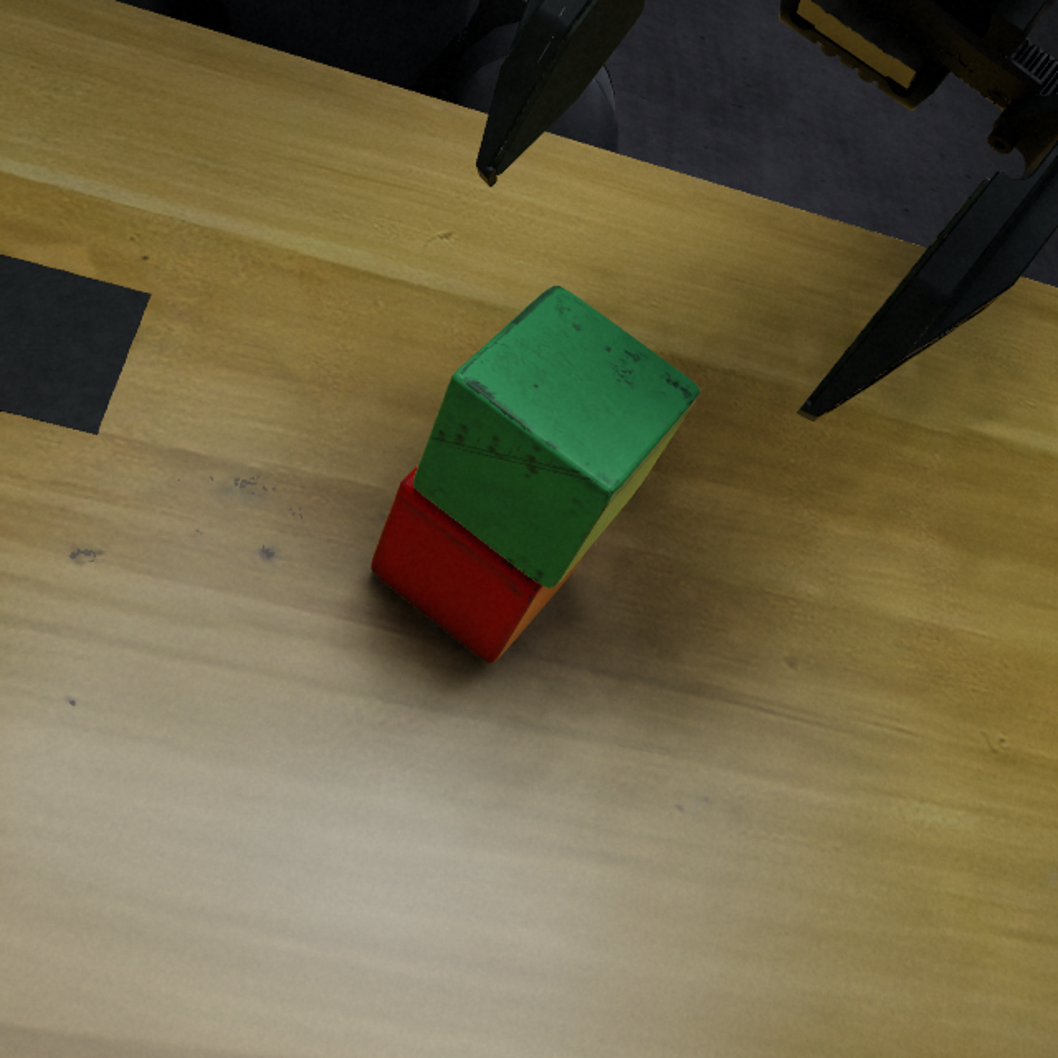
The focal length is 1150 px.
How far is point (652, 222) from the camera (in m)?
0.401
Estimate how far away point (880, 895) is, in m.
0.285
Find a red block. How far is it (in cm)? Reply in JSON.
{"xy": [476, 587], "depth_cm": 26.7}
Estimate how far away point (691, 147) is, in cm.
178.5
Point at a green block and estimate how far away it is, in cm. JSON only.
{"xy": [602, 414], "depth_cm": 23.3}
